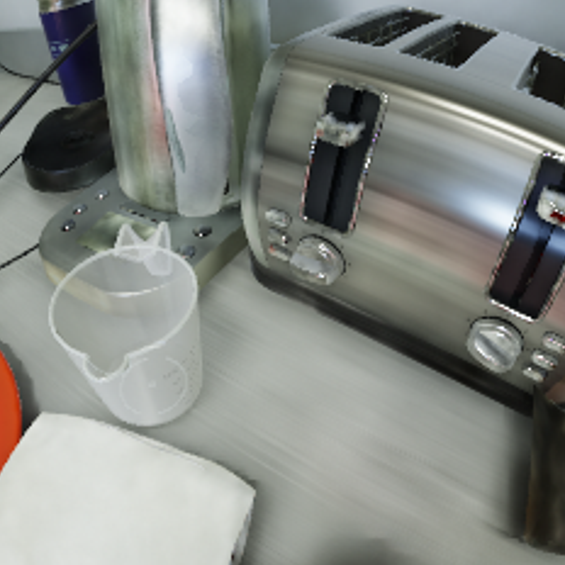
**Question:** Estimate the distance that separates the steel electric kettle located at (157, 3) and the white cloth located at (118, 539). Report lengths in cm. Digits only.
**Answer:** 28.1

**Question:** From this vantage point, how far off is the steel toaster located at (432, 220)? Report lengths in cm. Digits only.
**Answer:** 23.9

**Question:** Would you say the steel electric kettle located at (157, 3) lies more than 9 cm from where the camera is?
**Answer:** yes

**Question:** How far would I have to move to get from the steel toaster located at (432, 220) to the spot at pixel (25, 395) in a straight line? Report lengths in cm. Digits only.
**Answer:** 28.6

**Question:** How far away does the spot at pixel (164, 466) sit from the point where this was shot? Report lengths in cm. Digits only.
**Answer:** 23.9

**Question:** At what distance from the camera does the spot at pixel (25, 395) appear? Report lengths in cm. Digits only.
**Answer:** 29.1

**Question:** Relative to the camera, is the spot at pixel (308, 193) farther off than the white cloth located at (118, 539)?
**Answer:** yes

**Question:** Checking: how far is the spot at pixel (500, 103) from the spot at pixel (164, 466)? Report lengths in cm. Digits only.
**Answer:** 26.1

